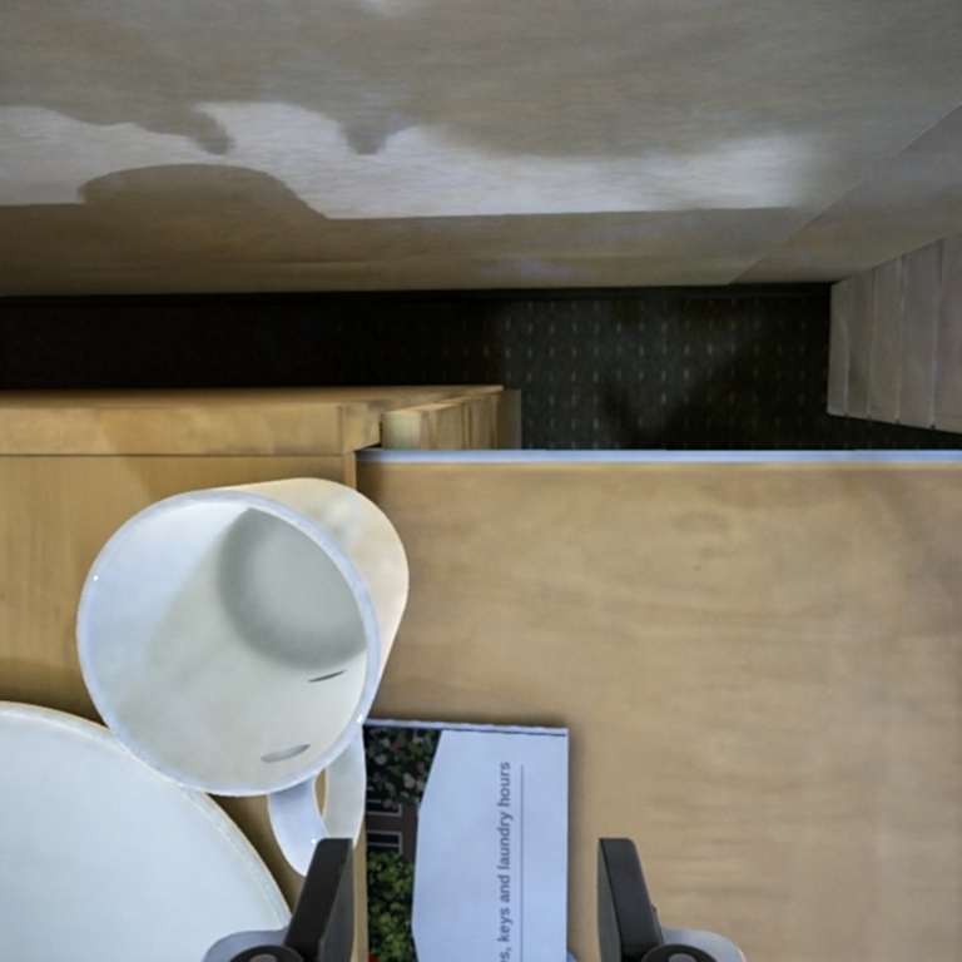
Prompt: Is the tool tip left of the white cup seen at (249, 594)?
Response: No

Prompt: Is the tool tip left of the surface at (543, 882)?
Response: Yes

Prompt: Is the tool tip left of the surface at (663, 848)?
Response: Yes

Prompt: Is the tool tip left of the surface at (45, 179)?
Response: No

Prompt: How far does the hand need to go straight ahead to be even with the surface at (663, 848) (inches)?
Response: 8 in

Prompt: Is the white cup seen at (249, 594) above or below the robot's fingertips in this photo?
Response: Above

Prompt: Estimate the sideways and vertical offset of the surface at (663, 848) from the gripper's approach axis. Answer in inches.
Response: 3 in right, 4 in down

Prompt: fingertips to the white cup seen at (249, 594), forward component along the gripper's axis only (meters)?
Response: 0.19 m

